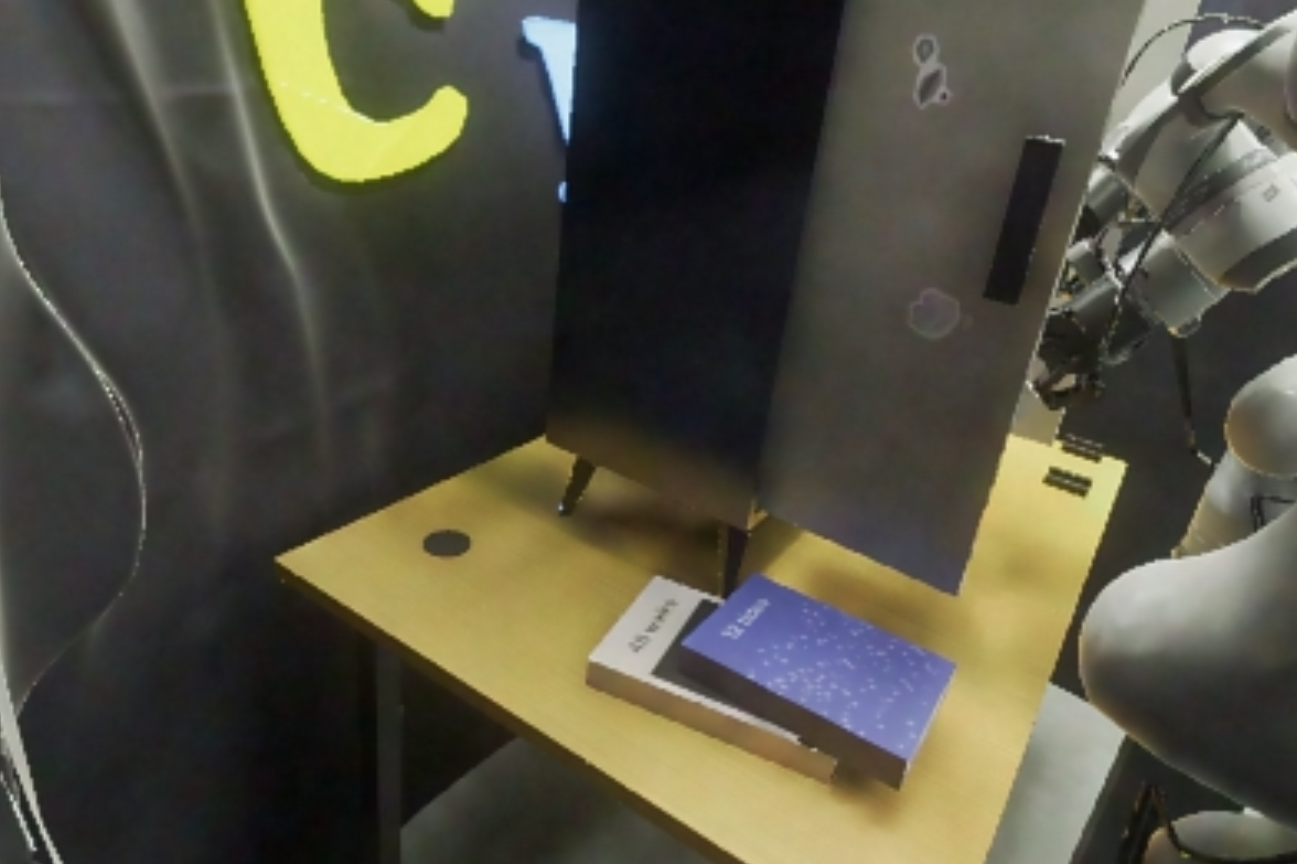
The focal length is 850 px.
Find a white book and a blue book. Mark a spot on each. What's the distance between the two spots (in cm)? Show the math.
White book: at (656, 633), depth ≈ 92.8 cm
Blue book: at (835, 667), depth ≈ 85.7 cm
Offset in the image plane ≈ 18.3 cm
Depth offset = 92.8 - 85.7 = 7.1 cm
Straight-line distance = √(offset in the image plane² + depth offset²) = √(18.3² + 7.1²) = 19.6 cm
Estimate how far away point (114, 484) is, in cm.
59.1
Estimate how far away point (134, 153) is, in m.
0.757
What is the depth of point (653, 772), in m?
0.798
